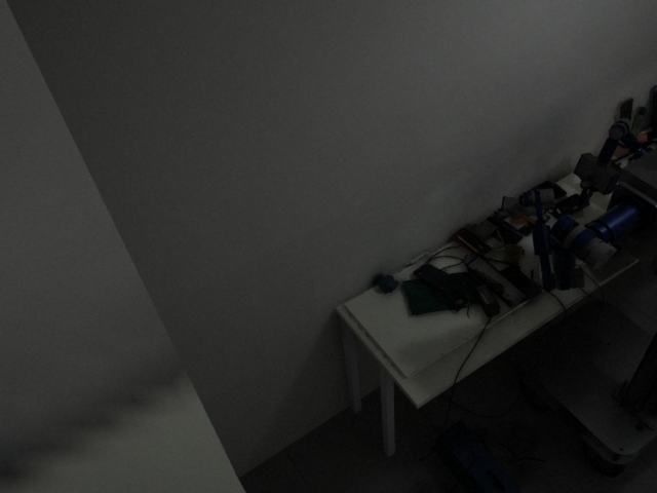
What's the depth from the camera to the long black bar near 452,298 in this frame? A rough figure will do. 7 ft.
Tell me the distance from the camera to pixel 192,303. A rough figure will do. 6 ft.
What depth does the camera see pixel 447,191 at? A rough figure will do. 7 ft.
